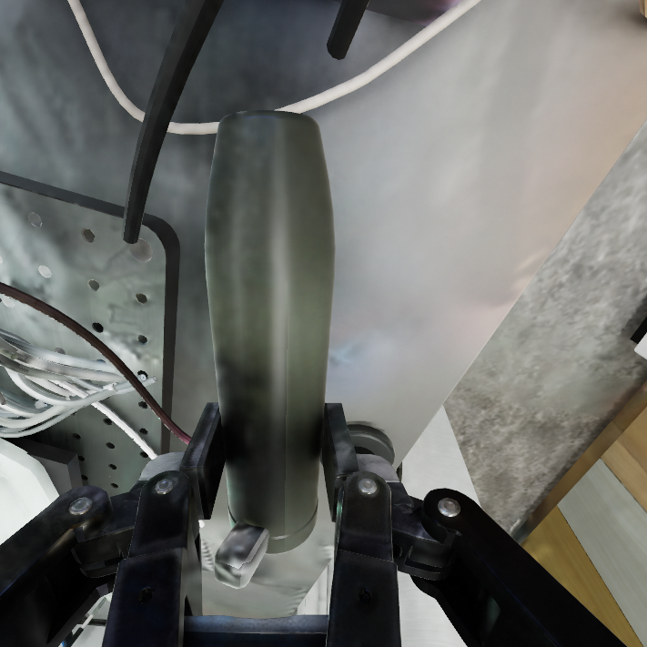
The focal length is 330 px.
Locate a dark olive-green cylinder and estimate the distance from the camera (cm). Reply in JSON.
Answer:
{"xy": [291, 218], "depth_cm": 8.1}

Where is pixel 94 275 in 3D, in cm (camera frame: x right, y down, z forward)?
(-11.9, -2.1, 15.6)

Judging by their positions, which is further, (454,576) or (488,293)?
(488,293)

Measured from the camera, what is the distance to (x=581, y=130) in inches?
5.88

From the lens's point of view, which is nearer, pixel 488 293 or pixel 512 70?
pixel 512 70

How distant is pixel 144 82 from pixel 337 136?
0.265ft

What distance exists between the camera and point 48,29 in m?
0.133

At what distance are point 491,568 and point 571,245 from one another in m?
1.292

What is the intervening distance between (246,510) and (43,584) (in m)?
0.066

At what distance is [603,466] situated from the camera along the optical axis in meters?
1.293

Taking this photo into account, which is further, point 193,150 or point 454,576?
point 193,150

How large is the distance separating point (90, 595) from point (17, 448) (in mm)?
184

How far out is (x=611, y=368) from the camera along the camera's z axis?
4.253ft

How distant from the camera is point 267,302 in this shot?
0.278ft

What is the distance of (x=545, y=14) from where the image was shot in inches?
5.36

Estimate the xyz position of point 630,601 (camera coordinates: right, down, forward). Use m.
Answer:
(0.975, 0.926, 1.067)

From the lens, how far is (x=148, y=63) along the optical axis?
0.138 meters

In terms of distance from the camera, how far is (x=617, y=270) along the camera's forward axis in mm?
1161
